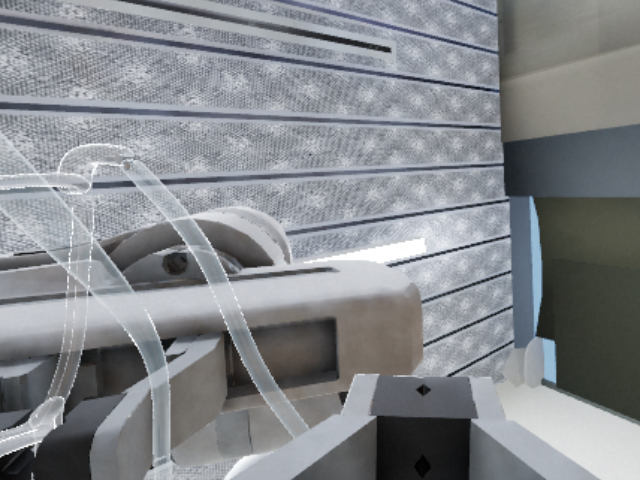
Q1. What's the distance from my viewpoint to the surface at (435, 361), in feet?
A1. 5.9

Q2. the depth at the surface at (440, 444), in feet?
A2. 0.2

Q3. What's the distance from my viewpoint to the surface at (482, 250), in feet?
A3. 6.1

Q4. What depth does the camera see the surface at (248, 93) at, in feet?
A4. 4.3

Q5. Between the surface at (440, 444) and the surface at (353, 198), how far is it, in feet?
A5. 4.8

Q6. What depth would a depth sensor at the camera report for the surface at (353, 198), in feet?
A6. 4.9

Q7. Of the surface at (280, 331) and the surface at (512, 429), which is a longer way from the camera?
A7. surface at (280, 331)

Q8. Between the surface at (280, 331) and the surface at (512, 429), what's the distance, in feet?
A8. 0.3

